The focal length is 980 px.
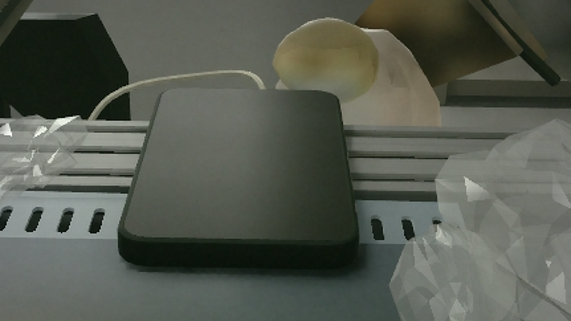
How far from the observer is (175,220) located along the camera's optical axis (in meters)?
0.333

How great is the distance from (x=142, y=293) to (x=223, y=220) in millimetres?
39

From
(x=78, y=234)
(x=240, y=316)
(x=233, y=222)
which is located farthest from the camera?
(x=78, y=234)

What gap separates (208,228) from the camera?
328 mm

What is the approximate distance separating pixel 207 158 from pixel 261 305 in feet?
0.284

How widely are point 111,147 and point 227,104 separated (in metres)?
0.054

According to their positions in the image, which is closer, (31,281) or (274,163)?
(31,281)

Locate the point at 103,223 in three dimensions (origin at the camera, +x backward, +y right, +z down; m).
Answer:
(-0.364, -0.067, 0.023)

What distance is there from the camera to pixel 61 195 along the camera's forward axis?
0.381 metres

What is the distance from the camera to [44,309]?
304mm

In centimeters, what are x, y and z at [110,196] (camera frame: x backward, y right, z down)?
(-38.1, -6.8, 1.4)

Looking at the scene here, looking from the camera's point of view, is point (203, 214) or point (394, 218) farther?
point (394, 218)

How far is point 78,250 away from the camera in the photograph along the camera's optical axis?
33.6 cm

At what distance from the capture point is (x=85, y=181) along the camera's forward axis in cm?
38.7

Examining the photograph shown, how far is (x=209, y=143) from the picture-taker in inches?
15.41

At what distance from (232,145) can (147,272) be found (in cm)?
8.3

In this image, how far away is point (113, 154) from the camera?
0.409 m

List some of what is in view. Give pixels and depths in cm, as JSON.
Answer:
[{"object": "black slab", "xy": [219, 167], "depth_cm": 37.2}]
